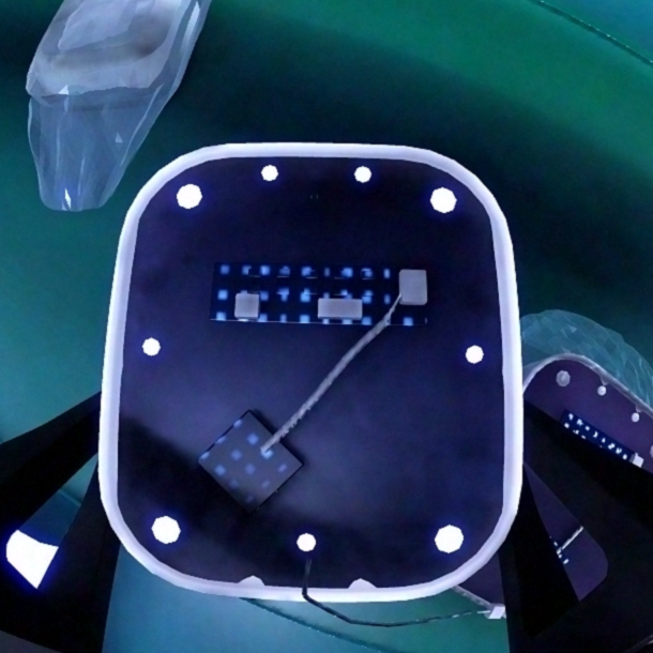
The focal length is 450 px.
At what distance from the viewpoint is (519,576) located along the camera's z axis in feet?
0.277

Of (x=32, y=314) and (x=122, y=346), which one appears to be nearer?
(x=122, y=346)

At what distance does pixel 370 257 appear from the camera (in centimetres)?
9.8

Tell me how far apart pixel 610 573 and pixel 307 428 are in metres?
0.064

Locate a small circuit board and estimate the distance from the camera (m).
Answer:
(239, 453), 0.088 m

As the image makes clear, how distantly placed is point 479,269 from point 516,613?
3.17 inches

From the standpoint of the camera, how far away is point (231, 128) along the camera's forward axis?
0.713ft

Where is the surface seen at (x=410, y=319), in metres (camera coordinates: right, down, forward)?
(0.018, -0.001, 0.093)

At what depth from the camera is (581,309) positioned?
20.3cm

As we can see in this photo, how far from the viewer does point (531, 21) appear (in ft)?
0.799

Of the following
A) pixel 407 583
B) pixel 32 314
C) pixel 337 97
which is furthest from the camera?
pixel 337 97

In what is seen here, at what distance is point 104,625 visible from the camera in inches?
3.22

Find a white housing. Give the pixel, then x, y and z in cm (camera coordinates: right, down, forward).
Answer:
[505, 264], at (4.1, -1.3, 9.5)

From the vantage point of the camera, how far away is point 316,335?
9.5 cm

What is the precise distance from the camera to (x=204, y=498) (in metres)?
0.088

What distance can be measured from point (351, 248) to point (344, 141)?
0.142m

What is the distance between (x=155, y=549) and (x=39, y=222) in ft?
0.650

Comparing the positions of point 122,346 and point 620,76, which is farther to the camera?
point 620,76

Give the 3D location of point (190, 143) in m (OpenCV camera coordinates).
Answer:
(-0.072, -0.095, 0.215)
